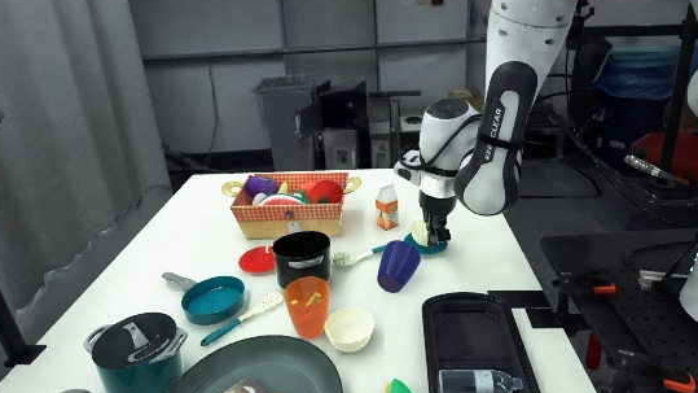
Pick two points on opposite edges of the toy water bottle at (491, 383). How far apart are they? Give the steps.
Physical size ≈ 11.8 cm
Opposite edges: (440, 383), (523, 383)
Size in the image = 523 - 440 = 83 px
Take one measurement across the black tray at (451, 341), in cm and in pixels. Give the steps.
Physical size ≈ 15.3 cm
Opposite edges: (426, 363), (526, 354)
Size in the image = √((526 - 426)² + (363 - 354)²) = 100 px
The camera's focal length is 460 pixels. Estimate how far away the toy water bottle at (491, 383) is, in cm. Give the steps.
Depth = focal length · physical size / size in the image = 460 · 11.8 / 83 = 65.4 cm
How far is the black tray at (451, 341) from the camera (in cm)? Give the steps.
Depth = focal length · physical size / size in the image = 460 · 15.3 / 100 = 70.4 cm
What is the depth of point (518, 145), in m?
0.648
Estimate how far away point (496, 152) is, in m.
0.661
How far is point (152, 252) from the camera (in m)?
1.048
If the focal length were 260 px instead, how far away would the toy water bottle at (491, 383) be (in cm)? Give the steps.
Depth = focal length · physical size / size in the image = 260 · 11.8 / 83 = 37.0 cm
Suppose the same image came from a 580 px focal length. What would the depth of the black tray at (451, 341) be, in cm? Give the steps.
Depth = focal length · physical size / size in the image = 580 · 15.3 / 100 = 88.7 cm
